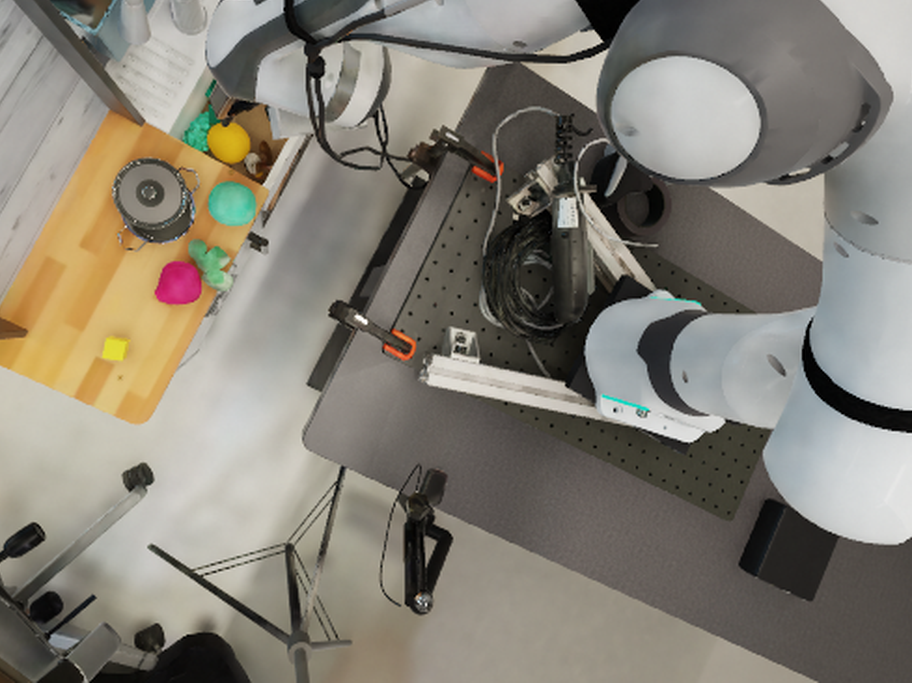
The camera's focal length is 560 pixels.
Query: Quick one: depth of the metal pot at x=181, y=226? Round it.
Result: 32 inches.
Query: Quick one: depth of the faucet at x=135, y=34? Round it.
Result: 26 inches.
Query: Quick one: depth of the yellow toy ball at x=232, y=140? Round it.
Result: 34 inches.
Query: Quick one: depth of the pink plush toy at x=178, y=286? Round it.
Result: 31 inches.
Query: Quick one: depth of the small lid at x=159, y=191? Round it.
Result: 31 inches.
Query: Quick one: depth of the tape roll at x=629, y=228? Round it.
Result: 31 inches.
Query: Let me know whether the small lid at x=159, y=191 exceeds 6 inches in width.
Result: No.
